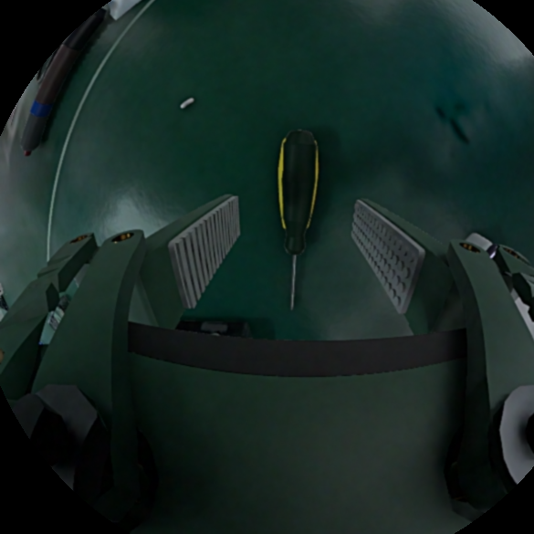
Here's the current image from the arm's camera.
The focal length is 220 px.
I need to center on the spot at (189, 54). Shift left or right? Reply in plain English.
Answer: Compared with the jaws, the spot at (189, 54) is off to the left.
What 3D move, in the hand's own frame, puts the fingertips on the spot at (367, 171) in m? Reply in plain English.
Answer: The fingertips will meet the spot at (367, 171) after a gripper-frame move of 0.055m right, 0.024m up and 0.050m forward.
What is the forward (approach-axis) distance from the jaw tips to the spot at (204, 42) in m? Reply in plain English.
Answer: Measured along the approach axis, the fingertips are short of the spot at (204, 42) by 0.051m.
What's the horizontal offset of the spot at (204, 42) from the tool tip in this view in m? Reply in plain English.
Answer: Laterally, the spot at (204, 42) lies away from the gripper tips by 0.073m left.
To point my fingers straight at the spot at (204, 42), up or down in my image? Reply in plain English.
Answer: To face the spot at (204, 42) head-on, the arm should shift in its camera frame up.
